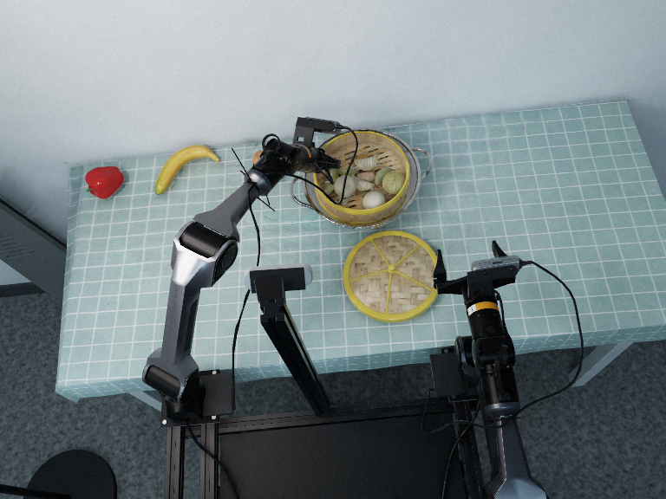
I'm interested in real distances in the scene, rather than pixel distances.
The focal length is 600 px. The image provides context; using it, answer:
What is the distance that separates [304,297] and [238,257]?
192mm

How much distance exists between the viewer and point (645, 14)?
129.5 cm

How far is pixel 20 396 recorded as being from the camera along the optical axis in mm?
2115

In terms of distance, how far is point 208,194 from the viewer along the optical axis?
4.978ft

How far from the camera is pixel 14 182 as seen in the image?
1.658 meters

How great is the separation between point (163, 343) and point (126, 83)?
622 millimetres

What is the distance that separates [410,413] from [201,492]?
0.448 meters

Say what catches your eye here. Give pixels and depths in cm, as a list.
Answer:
- bamboo lid (386,271): 133.5 cm
- yellow banana (185,158): 153.6 cm
- red bell pepper (106,180): 149.0 cm

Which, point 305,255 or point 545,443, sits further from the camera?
point 545,443

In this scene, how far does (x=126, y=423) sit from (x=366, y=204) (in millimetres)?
1248

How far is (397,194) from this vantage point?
4.392 feet

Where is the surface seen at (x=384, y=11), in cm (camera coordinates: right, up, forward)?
(10.5, 48.6, 123.3)

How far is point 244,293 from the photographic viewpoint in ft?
4.555

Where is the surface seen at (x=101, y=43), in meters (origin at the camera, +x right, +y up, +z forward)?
(-0.478, 0.426, 1.248)

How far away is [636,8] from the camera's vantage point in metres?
1.278

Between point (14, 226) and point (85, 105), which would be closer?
point (85, 105)

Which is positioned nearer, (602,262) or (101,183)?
(602,262)

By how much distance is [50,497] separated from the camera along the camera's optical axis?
181.0 centimetres
